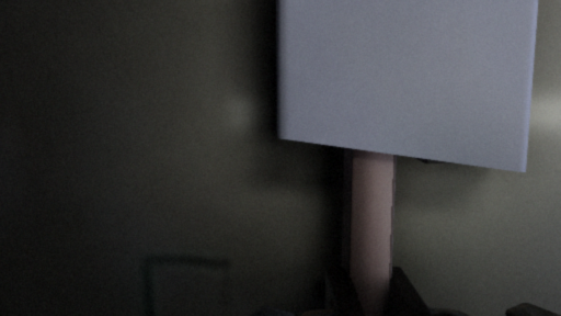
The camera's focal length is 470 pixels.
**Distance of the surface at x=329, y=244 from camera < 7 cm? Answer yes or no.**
No

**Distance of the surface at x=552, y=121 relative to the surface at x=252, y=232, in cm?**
Going straight from the surface at x=252, y=232 to the surface at x=552, y=121 covers 11.2 cm.

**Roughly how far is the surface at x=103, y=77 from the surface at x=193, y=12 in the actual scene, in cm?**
The estimated distance from the surface at x=193, y=12 to the surface at x=103, y=77 is 3.7 cm.

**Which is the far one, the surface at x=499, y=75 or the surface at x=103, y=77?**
Of the pair the surface at x=499, y=75 and the surface at x=103, y=77, the one farther out is the surface at x=103, y=77.

